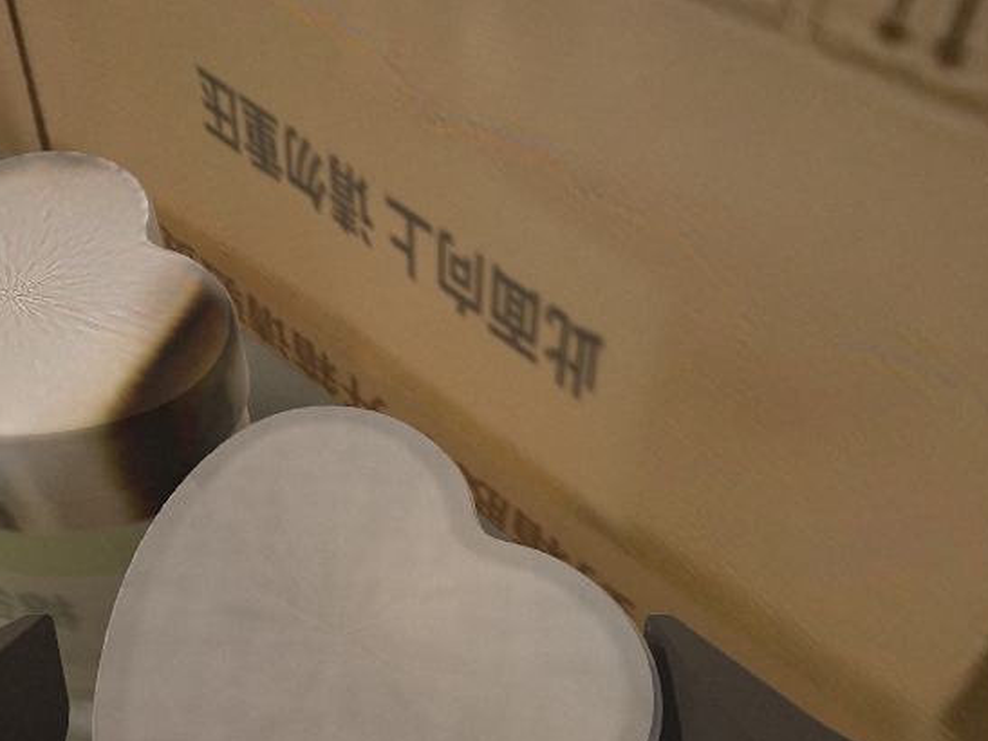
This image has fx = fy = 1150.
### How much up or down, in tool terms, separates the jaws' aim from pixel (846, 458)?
0.5 inches up

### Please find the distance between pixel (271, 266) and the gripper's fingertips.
4.4 inches

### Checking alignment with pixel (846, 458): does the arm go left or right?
Right

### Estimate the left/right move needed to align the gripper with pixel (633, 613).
1.6 inches right

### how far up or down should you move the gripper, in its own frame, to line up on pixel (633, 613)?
1.3 inches down

